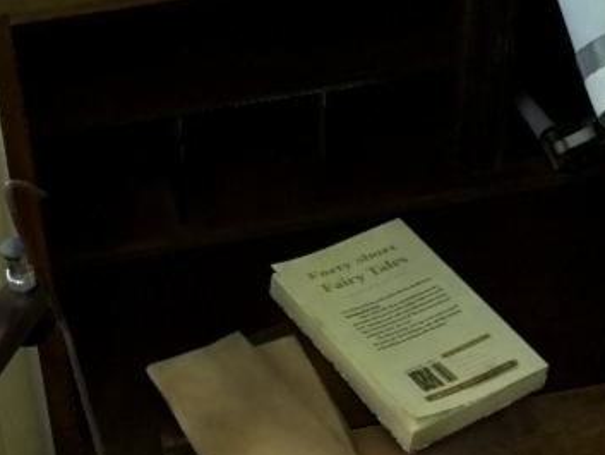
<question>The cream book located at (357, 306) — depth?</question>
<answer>approximately 1.43 m</answer>
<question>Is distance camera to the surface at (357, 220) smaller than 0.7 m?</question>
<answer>nope</answer>
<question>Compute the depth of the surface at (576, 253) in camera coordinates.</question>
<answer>approximately 1.50 m</answer>
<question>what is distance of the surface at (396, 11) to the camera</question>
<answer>approximately 1.52 m</answer>
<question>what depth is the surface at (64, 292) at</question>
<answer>approximately 1.47 m</answer>
